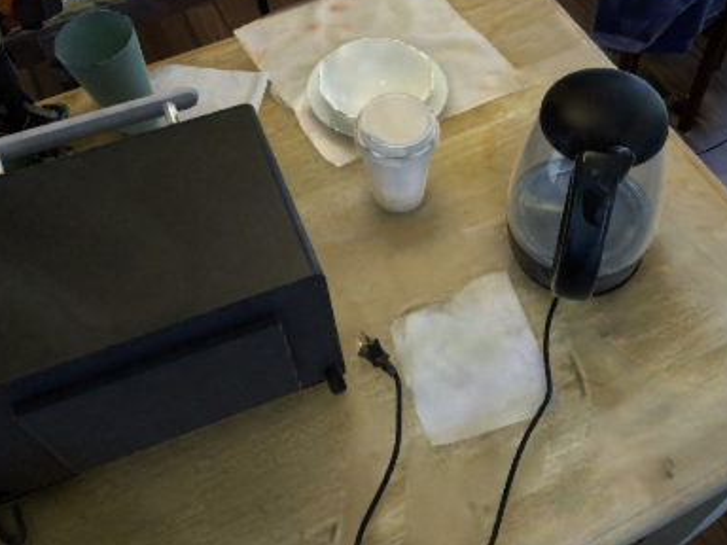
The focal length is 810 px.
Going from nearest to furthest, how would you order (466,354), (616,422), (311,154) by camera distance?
(616,422) → (466,354) → (311,154)

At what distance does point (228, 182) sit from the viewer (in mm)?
692

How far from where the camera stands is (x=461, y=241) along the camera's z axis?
89.1 cm

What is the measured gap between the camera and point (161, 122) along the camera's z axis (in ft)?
3.338

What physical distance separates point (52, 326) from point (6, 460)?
147 millimetres

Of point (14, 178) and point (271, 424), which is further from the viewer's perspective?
point (271, 424)

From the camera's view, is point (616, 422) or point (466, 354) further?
point (466, 354)

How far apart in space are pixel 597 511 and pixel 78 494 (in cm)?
47.7

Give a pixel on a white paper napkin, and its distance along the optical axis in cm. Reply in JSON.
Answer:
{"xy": [489, 341], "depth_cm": 81.9}

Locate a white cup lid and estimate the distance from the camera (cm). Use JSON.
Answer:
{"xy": [396, 135], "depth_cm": 81.9}

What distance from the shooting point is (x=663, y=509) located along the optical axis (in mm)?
718

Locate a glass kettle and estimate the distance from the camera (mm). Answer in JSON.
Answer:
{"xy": [601, 220], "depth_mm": 667}

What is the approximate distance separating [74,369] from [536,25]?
2.461ft

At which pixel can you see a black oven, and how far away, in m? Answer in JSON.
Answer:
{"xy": [40, 275], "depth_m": 0.655}

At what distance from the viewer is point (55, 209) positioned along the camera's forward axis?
68.9 centimetres

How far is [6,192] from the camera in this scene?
703 mm

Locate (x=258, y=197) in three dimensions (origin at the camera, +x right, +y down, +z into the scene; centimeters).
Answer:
(-8.6, -6.2, 68.1)

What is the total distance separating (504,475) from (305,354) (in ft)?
0.711

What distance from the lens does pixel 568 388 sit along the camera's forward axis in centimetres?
78.6

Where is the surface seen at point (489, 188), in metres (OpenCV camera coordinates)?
(0.146, -0.098, 0.928)

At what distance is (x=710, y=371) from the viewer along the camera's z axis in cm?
78.3
